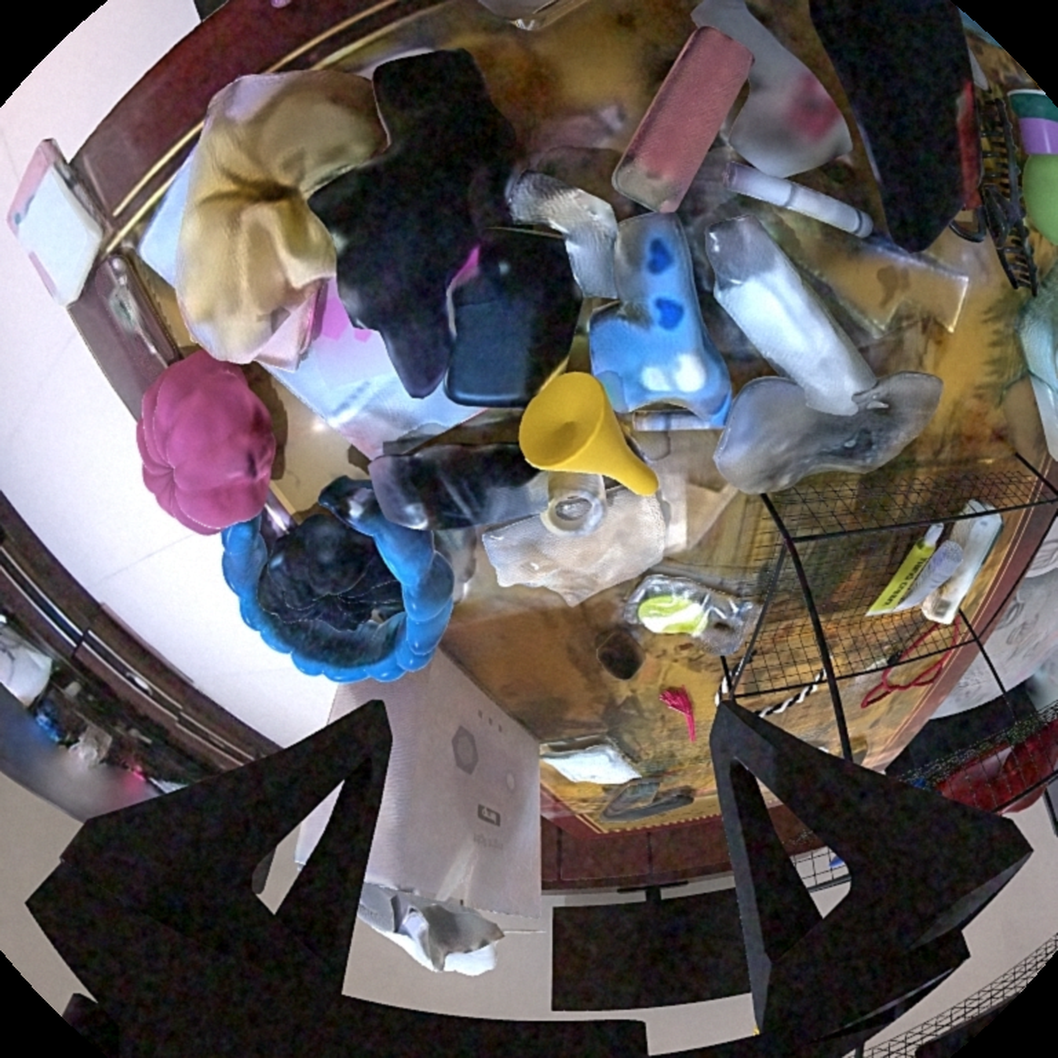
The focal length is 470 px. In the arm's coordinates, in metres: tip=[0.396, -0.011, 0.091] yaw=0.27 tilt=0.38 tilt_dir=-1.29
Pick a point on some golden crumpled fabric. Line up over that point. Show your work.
Golden crumpled fabric: pixel (262, 227)
Spot straight below the gripper: (547, 435)
Error right in the image: about -0.110 m
Error up in the image: about 0.106 m
Image right, in the arm's axes = (cos(yaw), sin(yaw)) = (cos(0.27), sin(0.27)) = (0.964, 0.267)
Image up, in the arm's axes = (-sin(yaw), cos(yaw)) = (-0.267, 0.964)
Move = error right * image right + error up * image up = -0.110 * (0.964, 0.267) + 0.106 * (-0.267, 0.964) = (-0.134, 0.073) m
New position = tip + move = (0.396, -0.011) + (-0.134, 0.073) = (0.262, 0.062) m
Length of the move = sqrt((-0.134)^2 + 0.073^2) = 0.153 m
Lined up before moving (within 0.02 m)? 0.153 >= 0.02, so no
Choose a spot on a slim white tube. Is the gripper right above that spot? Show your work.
Slim white tube: pixel (781, 189)
Spot straight below the gripper: (547, 435)
Error right in the image: about 0.103 m
Error up in the image: about 0.117 m
Image right, in the arm's axes = (cos(yaw), sin(yaw)) = (cos(0.27), sin(0.27)) = (0.964, 0.267)
Image up, in the arm's axes = (-sin(yaw), cos(yaw)) = (-0.267, 0.964)
Move = error right * image right + error up * image up = 0.103 * (0.964, 0.267) + 0.117 * (-0.267, 0.964) = (0.068, 0.140) m
New position = tip + move = (0.396, -0.011) + (0.068, 0.140) = (0.464, 0.129) m
Length of the move = sqrt(0.068^2 + 0.140^2) = 0.156 m
Lined up (within 0.02 m)? 0.156 >= 0.02, so no
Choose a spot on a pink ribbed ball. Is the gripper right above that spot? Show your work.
Pink ribbed ball: pixel (221, 424)
Spot straight below the gripper: (547, 435)
Error right in the image: about -0.173 m
Error up in the image: about 0.013 m
Image right, in the arm's axes = (cos(yaw), sin(yaw)) = (cos(0.27), sin(0.27)) = (0.964, 0.267)
Image up, in the arm's axes = (-sin(yaw), cos(yaw)) = (-0.267, 0.964)
Move = error right * image right + error up * image up = -0.173 * (0.964, 0.267) + 0.013 * (-0.267, 0.964) = (-0.170, -0.034) m
New position = tip + move = (0.396, -0.011) + (-0.170, -0.034) = (0.226, -0.045) m
Length of the move = sqrt((-0.170)^2 + (-0.034)^2) = 0.173 m
Lined up (within 0.02 m)? 0.173 >= 0.02, so no
